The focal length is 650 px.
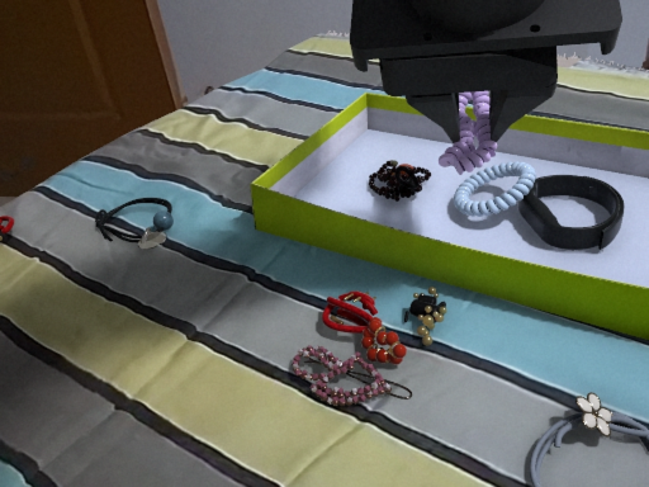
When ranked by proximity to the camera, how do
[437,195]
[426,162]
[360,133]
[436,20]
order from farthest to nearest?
[360,133] → [426,162] → [437,195] → [436,20]

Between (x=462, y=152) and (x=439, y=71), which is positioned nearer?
(x=439, y=71)

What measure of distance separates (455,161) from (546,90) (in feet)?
0.248

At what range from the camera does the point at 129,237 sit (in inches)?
16.93

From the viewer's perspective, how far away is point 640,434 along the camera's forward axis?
0.875ft

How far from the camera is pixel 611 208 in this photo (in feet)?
1.272

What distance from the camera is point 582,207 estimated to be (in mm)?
406

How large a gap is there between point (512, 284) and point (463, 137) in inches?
3.19

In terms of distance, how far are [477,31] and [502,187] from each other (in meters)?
0.200

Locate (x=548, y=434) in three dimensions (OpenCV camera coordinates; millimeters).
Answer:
(94, 80, 272)

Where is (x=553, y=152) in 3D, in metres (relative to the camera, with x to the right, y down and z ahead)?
(0.159, -0.063, 0.449)

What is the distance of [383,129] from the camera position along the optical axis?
1.687 feet

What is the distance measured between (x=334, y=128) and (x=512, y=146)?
5.08 inches

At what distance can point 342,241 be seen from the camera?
38.7 cm

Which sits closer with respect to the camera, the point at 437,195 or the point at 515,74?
the point at 515,74

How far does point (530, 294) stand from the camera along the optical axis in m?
0.334

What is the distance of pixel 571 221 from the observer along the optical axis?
1.297 ft
